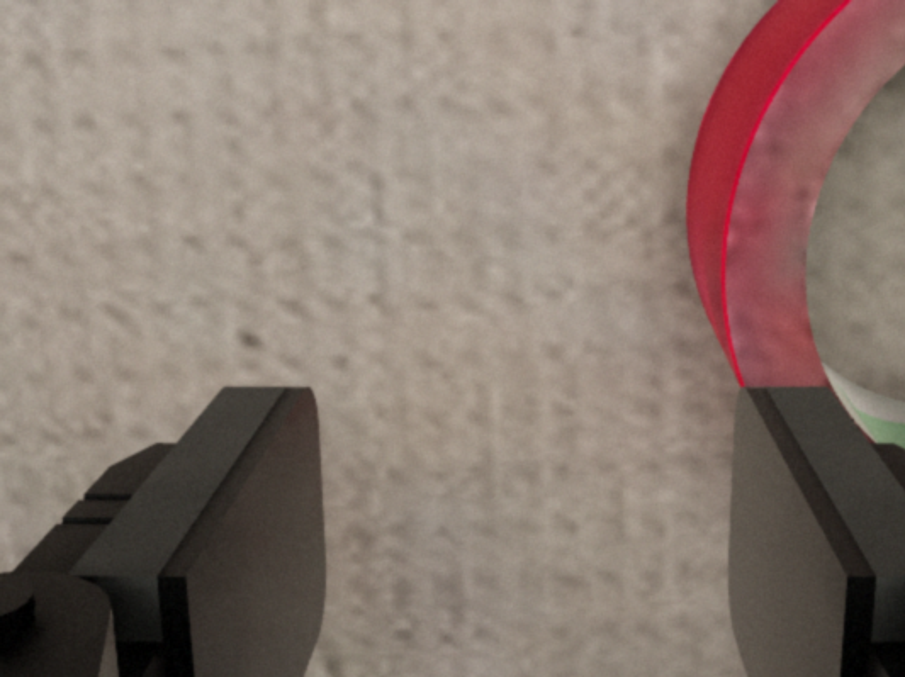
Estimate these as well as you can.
**Question:** How far must I translate sideways so my jaws align with the spot at 78,192 in cm?
**Answer:** 8.0 cm to the left

**Question:** how far left right up down to get on the spot at 328,526
I need it in cm.
**Answer:** 3.9 cm to the left and 5.9 cm down

**Question:** distance camera the spot at 78,192
I need it in cm.
**Answer:** 22.6 cm

**Question:** remaining fingertip advance to the spot at 328,526 in cm?
**Answer:** 12.9 cm

